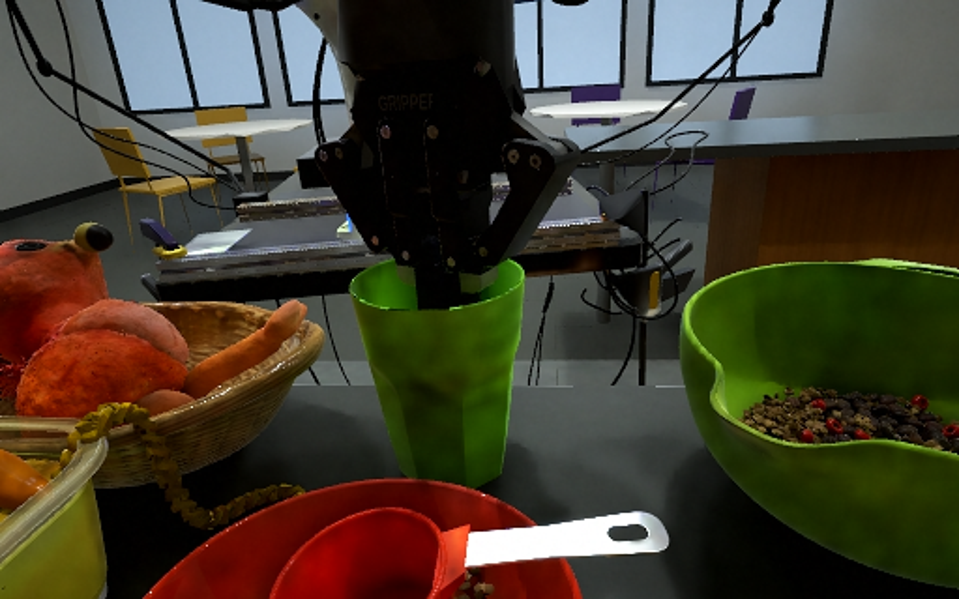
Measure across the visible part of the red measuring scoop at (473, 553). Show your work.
Real size ≈ 13.0 cm
Endpoints: (295, 553), (661, 553)
Size in the image = 661 − 295 = 366 px
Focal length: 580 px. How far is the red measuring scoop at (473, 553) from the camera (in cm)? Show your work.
Depth = focal length × real size / size in the image = 580 × 13.0 / 366 = 20.6 cm
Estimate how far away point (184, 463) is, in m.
0.301
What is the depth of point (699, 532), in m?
0.272
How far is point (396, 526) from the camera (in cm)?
22.3
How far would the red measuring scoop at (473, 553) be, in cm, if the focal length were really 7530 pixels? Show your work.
Depth = focal length × real size / size in the image = 7530 × 13.0 / 366 = 267.5 cm
